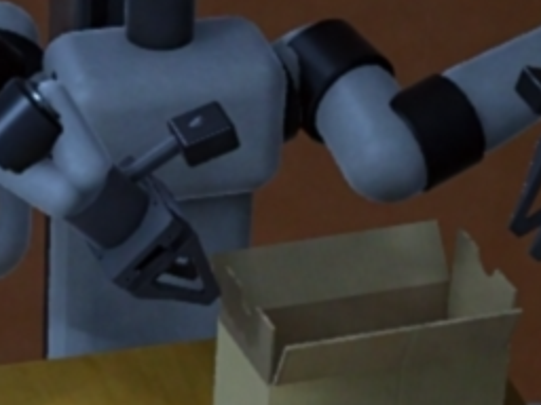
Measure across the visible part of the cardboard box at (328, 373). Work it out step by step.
Real size ≈ 23.4 cm
Edges: (213, 391), (509, 346)
Size in pixels = √((509 - 213)² + (391 - 346)²) = 299 px
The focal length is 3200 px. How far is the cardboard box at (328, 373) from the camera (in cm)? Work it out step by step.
Distance = focal length · real size / size in pixels = 3200 · 23.4 / 299 = 250.4 cm
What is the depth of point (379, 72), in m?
2.762
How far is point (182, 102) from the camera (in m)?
2.700
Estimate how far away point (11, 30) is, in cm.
273.8
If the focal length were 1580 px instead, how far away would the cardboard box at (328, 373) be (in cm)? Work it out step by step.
Distance = focal length · real size / size in pixels = 1580 · 23.4 / 299 = 123.7 cm
